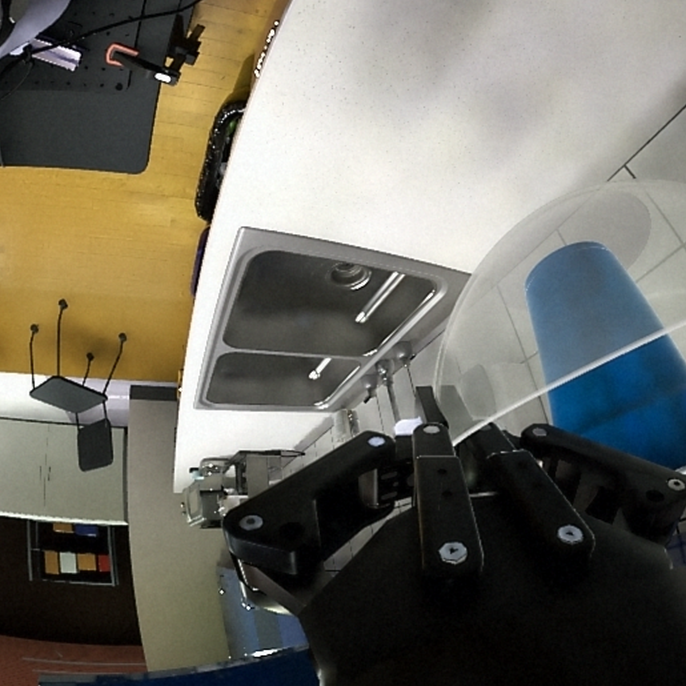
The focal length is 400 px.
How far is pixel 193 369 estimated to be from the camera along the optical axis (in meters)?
1.016

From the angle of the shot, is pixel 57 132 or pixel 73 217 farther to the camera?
pixel 73 217

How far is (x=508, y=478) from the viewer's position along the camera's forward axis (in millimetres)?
86

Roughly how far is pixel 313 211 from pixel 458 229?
27.5cm

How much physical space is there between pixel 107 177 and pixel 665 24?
5.763ft

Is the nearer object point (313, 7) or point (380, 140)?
point (313, 7)

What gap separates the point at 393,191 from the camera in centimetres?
59.6

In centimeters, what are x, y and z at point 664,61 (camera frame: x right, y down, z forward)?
(48.6, -44.6, 35.4)

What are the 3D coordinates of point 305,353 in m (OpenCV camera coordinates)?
(-0.099, 0.028, 1.042)

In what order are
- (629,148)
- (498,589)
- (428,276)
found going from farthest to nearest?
(428,276)
(629,148)
(498,589)

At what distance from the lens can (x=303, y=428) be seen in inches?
62.99

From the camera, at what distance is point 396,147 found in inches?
20.50

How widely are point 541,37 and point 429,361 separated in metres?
0.847

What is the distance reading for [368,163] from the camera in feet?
1.778

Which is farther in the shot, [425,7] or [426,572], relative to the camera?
[425,7]

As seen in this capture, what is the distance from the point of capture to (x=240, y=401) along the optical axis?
1284 mm

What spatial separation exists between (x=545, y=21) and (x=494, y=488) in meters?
0.554

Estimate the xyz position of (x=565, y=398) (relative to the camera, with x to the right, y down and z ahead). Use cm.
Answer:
(9.5, 2.4, 14.9)

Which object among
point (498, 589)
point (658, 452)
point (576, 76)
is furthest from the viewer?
point (576, 76)

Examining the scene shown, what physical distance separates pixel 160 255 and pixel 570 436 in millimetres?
1978

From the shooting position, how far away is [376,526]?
4.097 ft

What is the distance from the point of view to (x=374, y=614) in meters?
0.059

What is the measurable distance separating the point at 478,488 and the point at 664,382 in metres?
0.086
